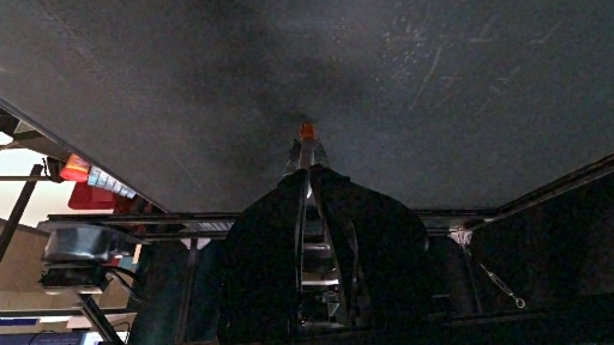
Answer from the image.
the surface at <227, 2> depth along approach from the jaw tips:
9.1 cm.
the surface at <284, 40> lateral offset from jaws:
Left: 1.1 cm.
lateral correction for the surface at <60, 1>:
Left: 15.8 cm.
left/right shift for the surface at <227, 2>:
Left: 4.9 cm.
